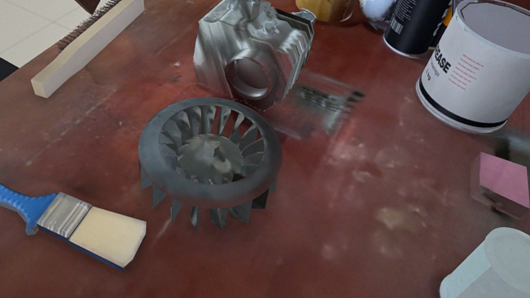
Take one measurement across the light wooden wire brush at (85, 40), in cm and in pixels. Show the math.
Physical span ≈ 4.0 cm
Endpoints: (75, 29), (97, 53)
Span in the image = √((97 - 75)² + (53 - 29)²) = 33 px
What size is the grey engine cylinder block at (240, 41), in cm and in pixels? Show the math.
Physical span ≈ 12.8 cm
Endpoints: (204, 15), (295, 81)
Span in the image = √((295 - 204)² + (81 - 15)²) = 112 px
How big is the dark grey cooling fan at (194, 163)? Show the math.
Physical span ≈ 13.1 cm
Endpoints: (138, 165), (282, 162)
Span in the image = √((282 - 138)² + (165 - 162)²) = 144 px
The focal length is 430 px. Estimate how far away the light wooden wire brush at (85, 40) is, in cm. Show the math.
Depth = focal length · physical span / span in the image = 430 · 4.0 / 33 = 52.1 cm
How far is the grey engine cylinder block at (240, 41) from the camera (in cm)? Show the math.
Depth = focal length · physical span / span in the image = 430 · 12.8 / 112 = 49.1 cm
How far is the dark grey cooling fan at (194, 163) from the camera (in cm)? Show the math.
Depth = focal length · physical span / span in the image = 430 · 13.1 / 144 = 39.1 cm
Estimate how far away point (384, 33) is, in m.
0.668
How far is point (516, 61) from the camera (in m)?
0.458
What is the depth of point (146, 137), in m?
0.407
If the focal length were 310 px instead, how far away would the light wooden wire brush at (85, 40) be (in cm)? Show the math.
Depth = focal length · physical span / span in the image = 310 · 4.0 / 33 = 37.6 cm
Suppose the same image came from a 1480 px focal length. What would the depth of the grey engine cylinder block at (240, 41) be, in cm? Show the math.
Depth = focal length · physical span / span in the image = 1480 · 12.8 / 112 = 169.1 cm
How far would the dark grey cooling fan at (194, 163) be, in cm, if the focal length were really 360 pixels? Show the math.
Depth = focal length · physical span / span in the image = 360 · 13.1 / 144 = 32.8 cm
